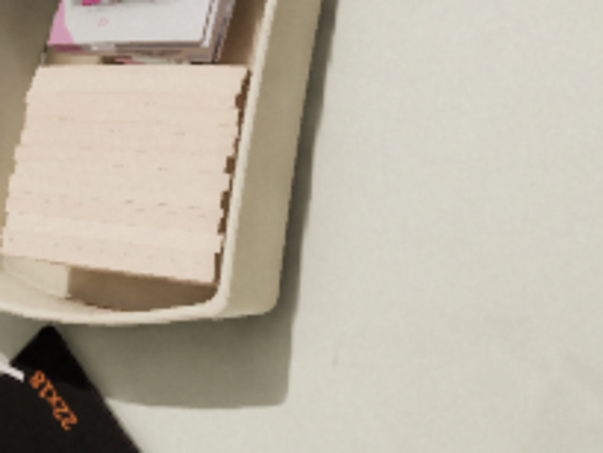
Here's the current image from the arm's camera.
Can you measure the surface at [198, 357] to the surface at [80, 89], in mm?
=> 112 millimetres
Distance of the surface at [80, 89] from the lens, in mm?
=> 222 millimetres
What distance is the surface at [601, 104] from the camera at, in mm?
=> 229 millimetres
